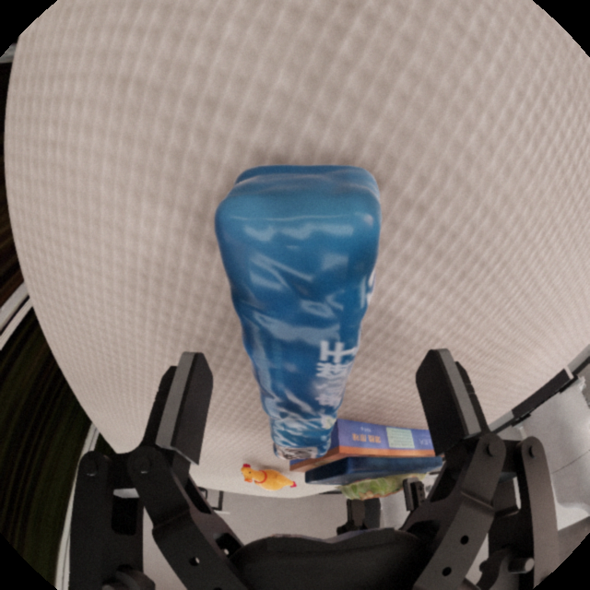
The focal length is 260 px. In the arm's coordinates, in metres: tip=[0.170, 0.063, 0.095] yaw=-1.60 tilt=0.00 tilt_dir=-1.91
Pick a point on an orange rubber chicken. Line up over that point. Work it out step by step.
Orange rubber chicken: pixel (269, 481)
Where the gripper would land: (312, 290)
Error right in the picture: about -0.050 m
Error up in the picture: about -0.383 m
Picture right, in the arm's axes = (cos(yaw), sin(yaw)) = (cos(-1.60), sin(-1.60)) = (-0.029, -1.000)
Picture up, in the arm's axes = (-sin(yaw), cos(yaw)) = (1.000, -0.029)
Move = error right * picture right + error up * picture up = -0.050 * (-0.029, -1.000) + (-0.383) * (1.000, -0.029) = (-0.382, 0.061) m
New position = tip + move = (0.170, 0.063) + (-0.382, 0.061) = (-0.212, 0.124) m
Length of the move = sqrt((-0.382)^2 + 0.061^2) = 0.387 m
Already lined up (within 0.02 m)? 0.387 >= 0.02, so no
